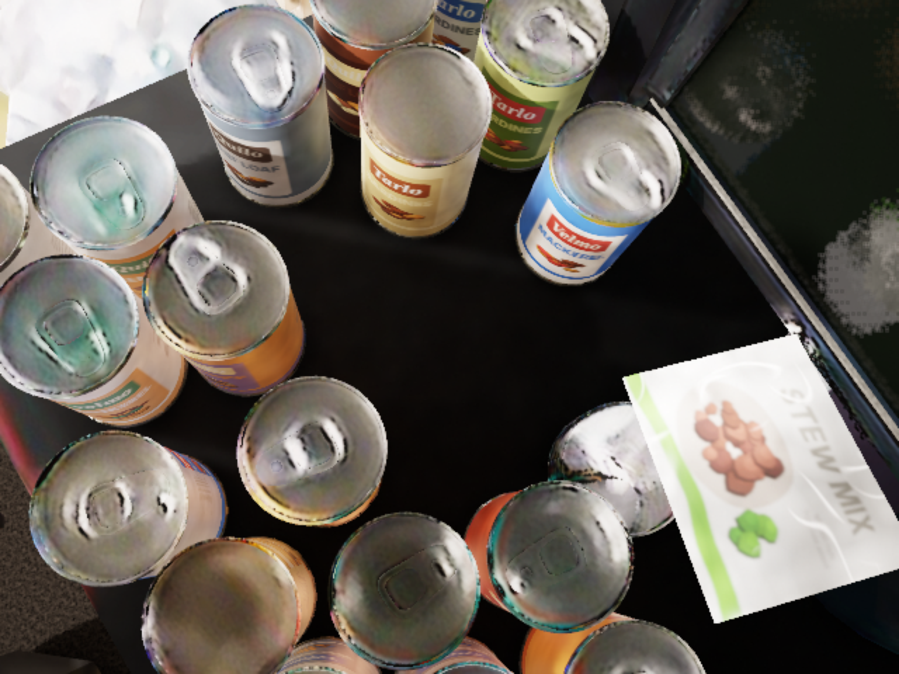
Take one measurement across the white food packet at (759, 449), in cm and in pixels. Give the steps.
Physical size ≈ 9.4 cm
Endpoints: (723, 352), (814, 593)
Apparent size = sqrt((814 - 723)^2 + (593 - 352)^2) = 258 px
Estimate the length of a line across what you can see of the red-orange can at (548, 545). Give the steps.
Physical size ≈ 5.3 cm
Endpoints: (530, 486), (576, 631)
Apparent size = sqrt((576 - 530)^2 + (631 - 486)^2) = 152 px
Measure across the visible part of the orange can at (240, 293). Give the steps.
Physical size ≈ 5.2 cm
Endpoints: (183, 356), (279, 253)
Apparent size = sqrt((279 - 183)^2 + (356 - 253)^2) = 141 px
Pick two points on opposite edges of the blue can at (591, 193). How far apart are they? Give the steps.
Physical size ≈ 5.1 cm
Endpoints: (548, 153), (637, 234)
Apparent size = sqrt((637 - 548)^2 + (234 - 153)^2) = 120 px
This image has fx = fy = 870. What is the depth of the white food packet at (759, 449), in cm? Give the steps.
Depth = focal length * physical size / apparent size = 870 * 9.4 / 258 = 31.7 cm
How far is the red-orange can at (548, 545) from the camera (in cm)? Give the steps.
Depth = focal length * physical size / apparent size = 870 * 5.3 / 152 = 30.3 cm
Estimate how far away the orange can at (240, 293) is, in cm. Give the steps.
Depth = focal length * physical size / apparent size = 870 * 5.2 / 141 = 32.1 cm
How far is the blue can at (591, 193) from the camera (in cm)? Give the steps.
Depth = focal length * physical size / apparent size = 870 * 5.1 / 120 = 37.0 cm
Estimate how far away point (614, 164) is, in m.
0.349
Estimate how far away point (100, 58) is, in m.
1.001
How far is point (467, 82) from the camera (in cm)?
35.1
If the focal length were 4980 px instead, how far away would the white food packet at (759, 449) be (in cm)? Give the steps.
Depth = focal length * physical size / apparent size = 4980 * 9.4 / 258 = 181.4 cm
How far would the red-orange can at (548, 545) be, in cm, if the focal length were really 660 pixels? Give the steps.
Depth = focal length * physical size / apparent size = 660 * 5.3 / 152 = 23.0 cm
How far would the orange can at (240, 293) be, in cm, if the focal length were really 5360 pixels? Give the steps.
Depth = focal length * physical size / apparent size = 5360 * 5.2 / 141 = 197.7 cm
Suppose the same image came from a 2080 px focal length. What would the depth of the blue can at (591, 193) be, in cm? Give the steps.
Depth = focal length * physical size / apparent size = 2080 * 5.1 / 120 = 88.4 cm
